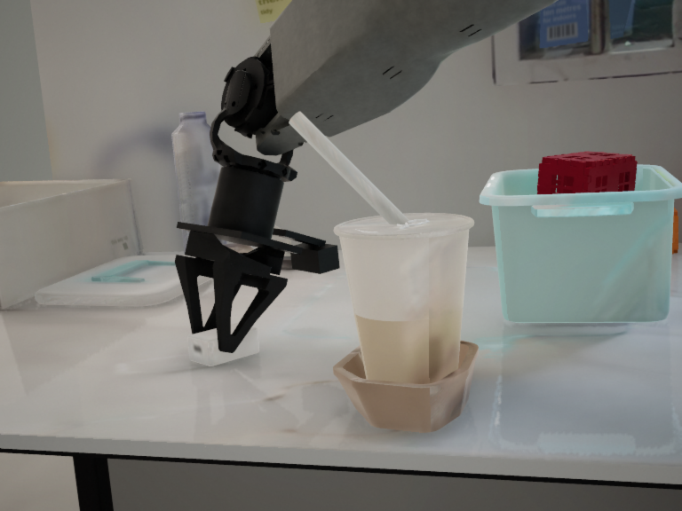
Prompt: Distance from the drinking straw @ 339,159 to the white lid @ 122,287?
Response: 50.5 cm

Prompt: Give an estimate of the distance between the small white charger cube @ 202,354 and the brown cup holder @ 413,417.
Response: 24.7 cm

Prompt: How long would a straight line from the teal plastic bin @ 541,237 to the spot at pixel 378,11 be?
Response: 26.3 cm

Prompt: please estimate depth for the brown cup holder @ 413,417
Response: 57.5 cm

Prompt: Estimate the distance from the camera to the white lid @ 122,287.
Response: 103.8 cm

Prompt: Which is at a greater distance from the camera, the spot at pixel 375,372 or the teal plastic bin @ 541,237?
Response: The teal plastic bin @ 541,237

Prompt: Let me know the depth of the small white charger cube @ 202,354.
Response: 75.8 cm

Prompt: what depth is the drinking straw @ 339,159 at
Response: 61.4 cm

